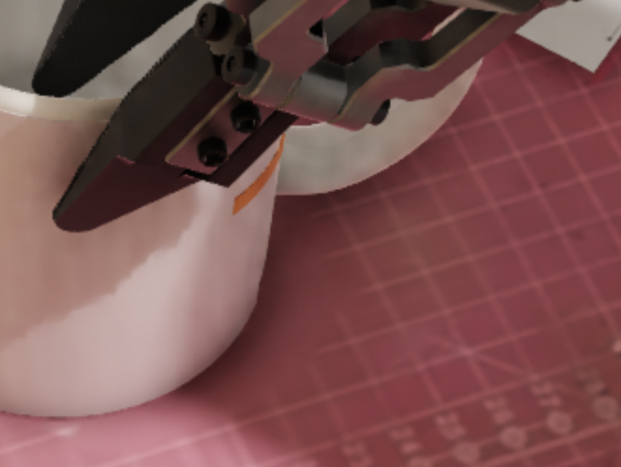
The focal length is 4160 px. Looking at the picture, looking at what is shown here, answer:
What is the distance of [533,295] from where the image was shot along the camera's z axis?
831 mm

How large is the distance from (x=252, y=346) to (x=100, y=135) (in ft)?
0.36

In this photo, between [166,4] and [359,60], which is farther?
[166,4]

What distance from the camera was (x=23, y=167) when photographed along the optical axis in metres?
0.74

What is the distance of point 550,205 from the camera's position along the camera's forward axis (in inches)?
33.24

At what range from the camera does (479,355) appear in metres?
0.82

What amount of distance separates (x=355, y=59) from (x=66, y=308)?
10.1 cm

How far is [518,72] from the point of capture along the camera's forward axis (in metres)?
0.86

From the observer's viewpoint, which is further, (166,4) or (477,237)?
(477,237)

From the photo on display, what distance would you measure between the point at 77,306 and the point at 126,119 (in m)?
0.07

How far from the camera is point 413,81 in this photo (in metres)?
0.68

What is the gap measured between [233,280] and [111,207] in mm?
70

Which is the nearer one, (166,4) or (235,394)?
(166,4)

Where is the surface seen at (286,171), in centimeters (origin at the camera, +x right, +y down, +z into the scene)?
(-0.5, -1.2, 81.9)

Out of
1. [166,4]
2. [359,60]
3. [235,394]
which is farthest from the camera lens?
[235,394]

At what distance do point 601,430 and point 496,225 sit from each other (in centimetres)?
5.2

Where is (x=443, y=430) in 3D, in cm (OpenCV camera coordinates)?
(2.6, 3.8, 80.9)

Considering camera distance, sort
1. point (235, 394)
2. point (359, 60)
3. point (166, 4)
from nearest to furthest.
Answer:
1. point (359, 60)
2. point (166, 4)
3. point (235, 394)

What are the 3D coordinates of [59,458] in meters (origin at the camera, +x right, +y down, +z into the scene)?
(-0.048, 0.043, 0.797)

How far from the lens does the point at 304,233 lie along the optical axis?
83.4 cm

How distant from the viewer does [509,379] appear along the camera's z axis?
81.8 centimetres

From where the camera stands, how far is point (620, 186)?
849mm
